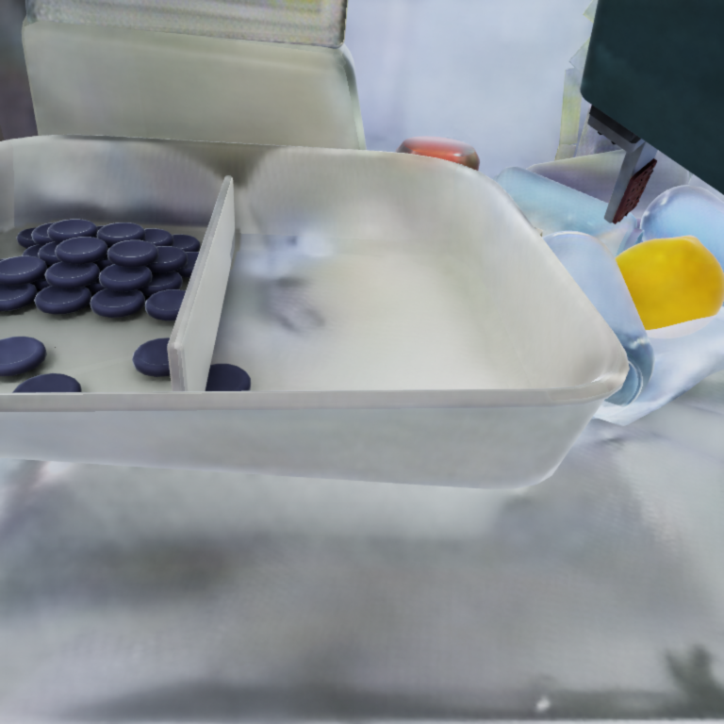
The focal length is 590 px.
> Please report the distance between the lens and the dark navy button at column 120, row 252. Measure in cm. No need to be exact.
18 cm
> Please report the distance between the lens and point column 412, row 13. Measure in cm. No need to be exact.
50 cm
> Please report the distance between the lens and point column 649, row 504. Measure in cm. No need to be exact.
24 cm
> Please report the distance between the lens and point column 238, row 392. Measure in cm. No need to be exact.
10 cm
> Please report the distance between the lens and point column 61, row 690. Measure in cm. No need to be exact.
16 cm
